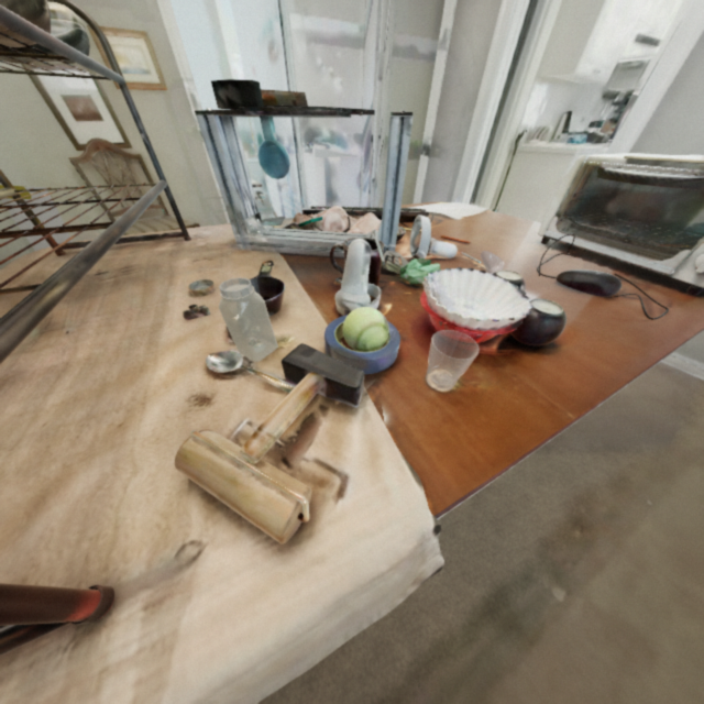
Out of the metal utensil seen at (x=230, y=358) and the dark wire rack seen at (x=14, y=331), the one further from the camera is the metal utensil.
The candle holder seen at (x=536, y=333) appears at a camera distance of 33.8 cm.
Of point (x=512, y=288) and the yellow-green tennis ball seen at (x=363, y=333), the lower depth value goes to the yellow-green tennis ball seen at (x=363, y=333).
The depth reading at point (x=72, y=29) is 34.5 cm.
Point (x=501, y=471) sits 22.9 cm from the camera.
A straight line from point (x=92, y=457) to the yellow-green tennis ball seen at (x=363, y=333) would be 30.7 cm long.
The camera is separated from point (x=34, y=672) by 14.1 cm.
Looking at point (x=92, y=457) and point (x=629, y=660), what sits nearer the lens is point (x=92, y=457).
